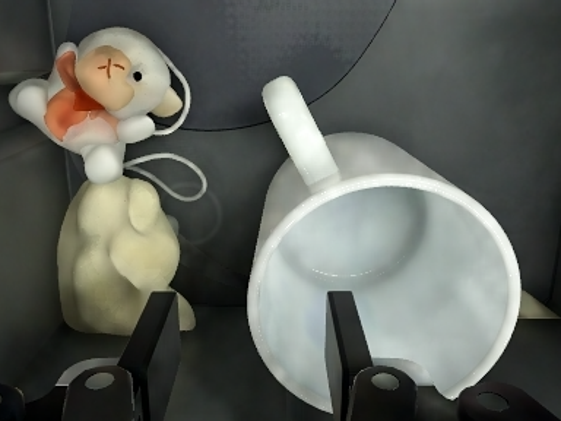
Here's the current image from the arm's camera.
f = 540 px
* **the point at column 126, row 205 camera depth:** 20.8 centimetres.
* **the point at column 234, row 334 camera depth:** 23.0 centimetres.
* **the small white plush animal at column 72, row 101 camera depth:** 20.4 centimetres.
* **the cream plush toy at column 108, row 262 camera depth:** 21.4 centimetres.
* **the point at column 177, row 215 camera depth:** 23.9 centimetres.
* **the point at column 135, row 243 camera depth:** 20.5 centimetres.
